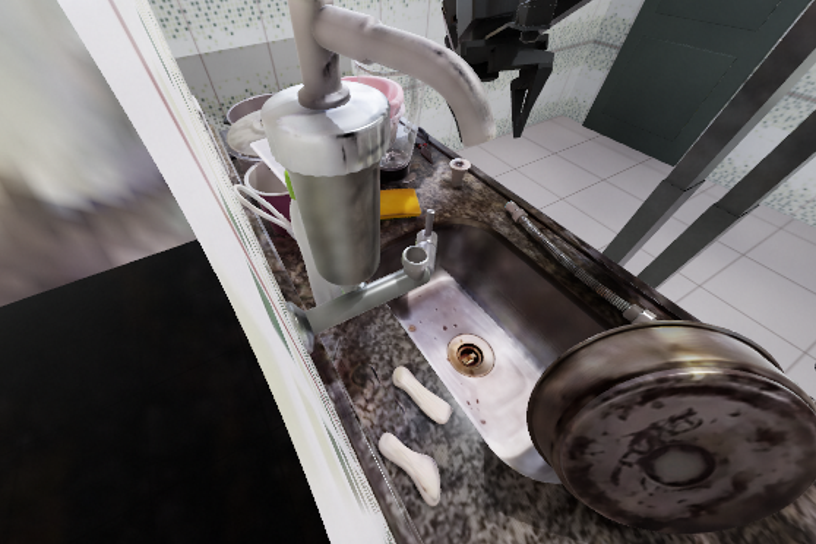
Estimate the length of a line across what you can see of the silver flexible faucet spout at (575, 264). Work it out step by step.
Actual span: about 28.8 cm
Edges: (505, 206), (636, 315)
Apparent span = sqrt((636 - 505)^2 + (315 - 206)^2) = 170 px
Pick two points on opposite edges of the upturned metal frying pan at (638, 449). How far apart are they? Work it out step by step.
Actual span: about 19.4 cm
Edges: (642, 529), (713, 324)
Apparent span = sqrt((713 - 642)^2 + (529 - 324)^2) = 217 px
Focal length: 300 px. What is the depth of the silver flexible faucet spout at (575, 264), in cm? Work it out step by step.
Depth = focal length * actual span / apparent span = 300 * 28.8 / 170 = 50.8 cm
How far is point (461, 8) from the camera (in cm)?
35.5
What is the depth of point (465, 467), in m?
0.340
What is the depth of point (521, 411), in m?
0.519
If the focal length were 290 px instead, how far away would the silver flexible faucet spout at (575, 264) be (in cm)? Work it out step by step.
Depth = focal length * actual span / apparent span = 290 * 28.8 / 170 = 49.1 cm
